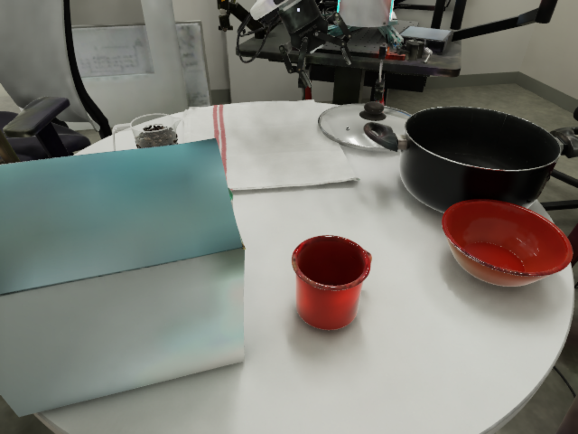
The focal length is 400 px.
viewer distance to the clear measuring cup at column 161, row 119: 79.1 centimetres
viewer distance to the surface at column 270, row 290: 53.3 centimetres
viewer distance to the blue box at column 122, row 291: 34.1 centimetres
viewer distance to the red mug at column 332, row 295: 44.1 centimetres
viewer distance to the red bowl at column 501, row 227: 60.8 centimetres
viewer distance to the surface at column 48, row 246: 33.3 centimetres
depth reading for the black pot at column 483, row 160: 79.6 centimetres
